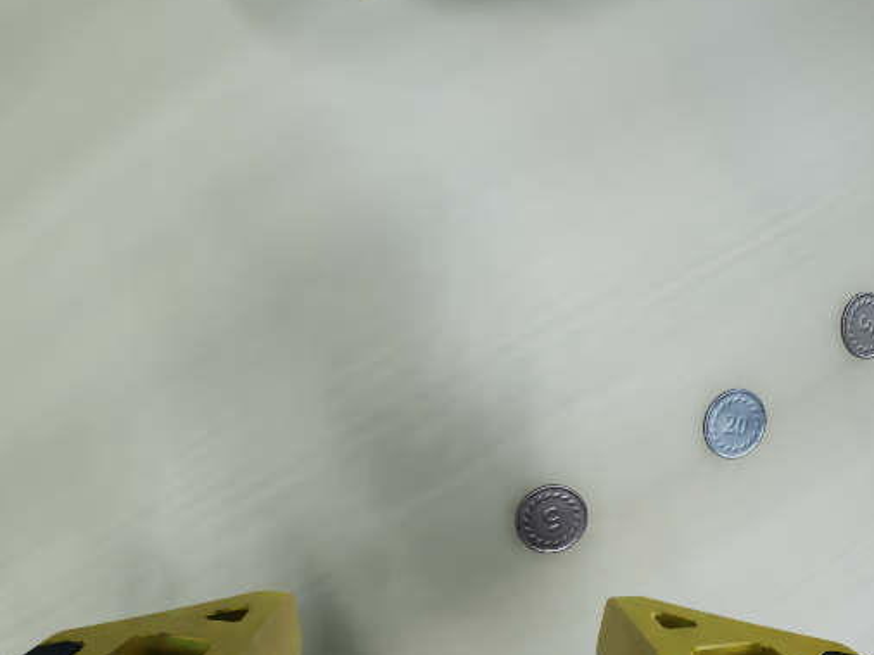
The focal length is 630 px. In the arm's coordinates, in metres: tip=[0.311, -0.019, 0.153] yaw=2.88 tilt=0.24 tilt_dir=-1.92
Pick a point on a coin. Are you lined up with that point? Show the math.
Coin: at (541, 510)
Going straight down, the gripper lands at: (438, 444)
Offset right in the picture: about 0.034 m
Offset up in the picture: about -0.022 m
Picture right, in the arm's axes = (cos(yaw), sin(yaw)) = (cos(2.88), sin(2.88)) = (-0.966, 0.259)
Picture up, in the arm's axes = (-sin(yaw), cos(yaw)) = (-0.259, -0.966)
Move = offset right * picture right + offset up * picture up = 0.034 * (-0.966, 0.259) + (-0.022) * (-0.259, -0.966) = (-0.027, 0.030) m
New position = tip + move = (0.311, -0.019) + (-0.027, 0.030) = (0.284, 0.011) m
Length of the move = sqrt((-0.027)^2 + 0.030^2) = 0.040 m
Lined up (within 0.02 m)? 0.040 >= 0.02, so no
